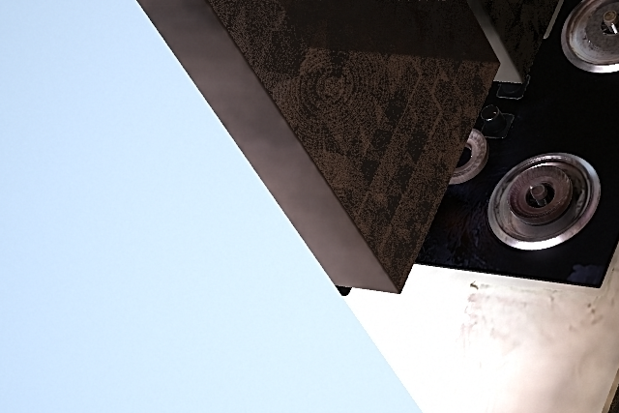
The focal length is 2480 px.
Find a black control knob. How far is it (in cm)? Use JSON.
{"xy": [498, 124], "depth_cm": 462.8}
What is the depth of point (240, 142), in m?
3.31
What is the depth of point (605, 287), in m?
4.36
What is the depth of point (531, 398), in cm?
428.6
